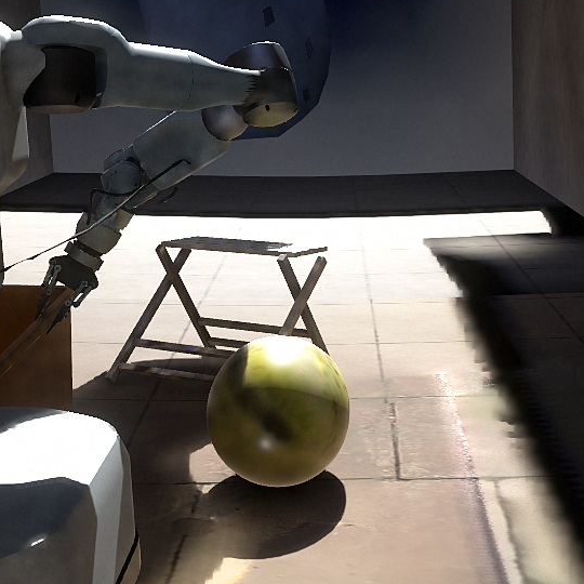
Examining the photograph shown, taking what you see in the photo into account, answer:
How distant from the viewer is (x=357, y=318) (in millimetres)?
3473

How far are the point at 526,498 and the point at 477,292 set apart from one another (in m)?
1.75

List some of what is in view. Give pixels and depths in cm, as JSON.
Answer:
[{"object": "yellow-green melon", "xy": [280, 443], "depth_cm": 202.6}, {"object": "slatted seat", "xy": [177, 263], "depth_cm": 298.7}]

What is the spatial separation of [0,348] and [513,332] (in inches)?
55.07

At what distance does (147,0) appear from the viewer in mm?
3333

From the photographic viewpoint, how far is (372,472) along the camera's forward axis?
222.9 centimetres

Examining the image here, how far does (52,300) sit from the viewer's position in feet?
7.72

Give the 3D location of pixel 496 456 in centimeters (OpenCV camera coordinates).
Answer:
(36.8, 29.6, 228.4)

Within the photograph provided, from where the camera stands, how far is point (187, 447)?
94.31 inches

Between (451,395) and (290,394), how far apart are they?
0.74 meters

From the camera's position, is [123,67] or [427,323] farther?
[427,323]

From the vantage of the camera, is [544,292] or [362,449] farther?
[544,292]

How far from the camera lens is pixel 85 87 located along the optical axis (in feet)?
5.48

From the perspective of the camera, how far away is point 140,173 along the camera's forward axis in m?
2.11

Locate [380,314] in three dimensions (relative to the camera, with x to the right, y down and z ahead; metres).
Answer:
(0.244, 0.061, 3.520)

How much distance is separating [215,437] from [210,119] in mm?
525

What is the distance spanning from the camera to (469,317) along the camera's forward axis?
11.280 feet

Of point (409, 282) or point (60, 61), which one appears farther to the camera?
point (409, 282)
